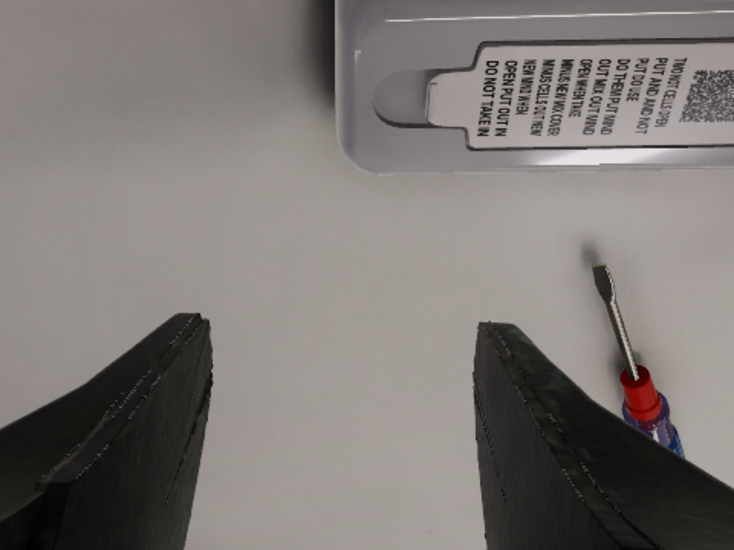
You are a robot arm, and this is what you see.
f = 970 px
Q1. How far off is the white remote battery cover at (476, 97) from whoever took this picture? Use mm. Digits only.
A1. 185

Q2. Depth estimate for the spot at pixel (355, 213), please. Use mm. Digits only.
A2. 235

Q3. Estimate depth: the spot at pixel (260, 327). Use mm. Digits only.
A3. 265

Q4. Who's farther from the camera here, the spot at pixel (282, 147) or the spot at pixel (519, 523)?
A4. spot at pixel (282, 147)

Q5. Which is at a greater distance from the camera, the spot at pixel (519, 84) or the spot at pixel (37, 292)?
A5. spot at pixel (37, 292)

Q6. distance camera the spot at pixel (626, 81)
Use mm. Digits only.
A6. 184

